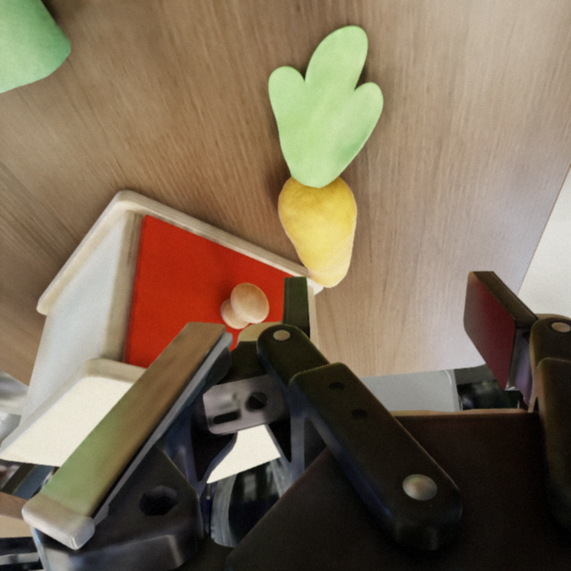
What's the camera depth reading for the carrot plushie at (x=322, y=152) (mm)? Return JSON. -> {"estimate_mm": 232}
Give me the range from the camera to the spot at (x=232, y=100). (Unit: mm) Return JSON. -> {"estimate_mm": 229}
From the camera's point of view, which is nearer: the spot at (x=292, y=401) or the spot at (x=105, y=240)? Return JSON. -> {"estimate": "spot at (x=292, y=401)"}
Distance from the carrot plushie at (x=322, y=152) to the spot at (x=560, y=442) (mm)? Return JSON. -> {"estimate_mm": 177}
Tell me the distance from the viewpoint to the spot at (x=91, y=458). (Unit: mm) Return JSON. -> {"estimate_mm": 81}
